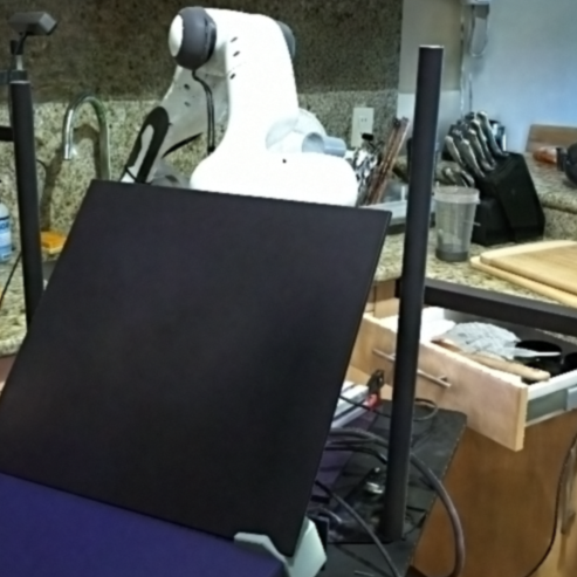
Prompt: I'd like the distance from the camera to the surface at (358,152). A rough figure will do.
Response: 213 centimetres.

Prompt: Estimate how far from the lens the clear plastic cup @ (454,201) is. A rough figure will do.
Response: 195 centimetres.

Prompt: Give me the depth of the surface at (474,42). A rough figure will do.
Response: 278 centimetres.

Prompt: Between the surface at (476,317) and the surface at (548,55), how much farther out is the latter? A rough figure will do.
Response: 99 centimetres.

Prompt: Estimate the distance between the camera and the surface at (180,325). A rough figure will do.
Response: 105 centimetres.

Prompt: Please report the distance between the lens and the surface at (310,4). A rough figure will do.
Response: 238 centimetres.

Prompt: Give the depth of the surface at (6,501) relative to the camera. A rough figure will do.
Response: 98 centimetres.

